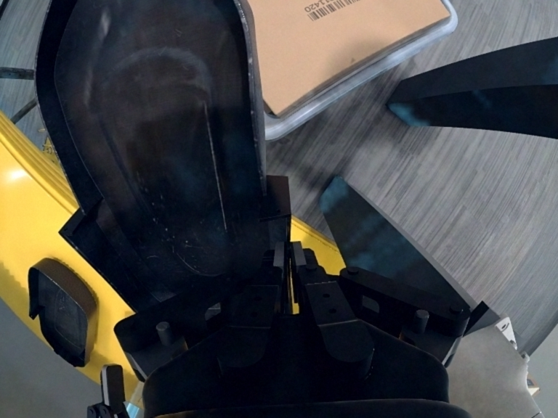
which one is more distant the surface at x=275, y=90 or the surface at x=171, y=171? the surface at x=275, y=90
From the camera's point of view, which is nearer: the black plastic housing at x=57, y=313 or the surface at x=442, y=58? the black plastic housing at x=57, y=313
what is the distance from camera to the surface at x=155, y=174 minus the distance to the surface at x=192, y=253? -0.046 m
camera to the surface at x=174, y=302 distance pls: 0.086 m
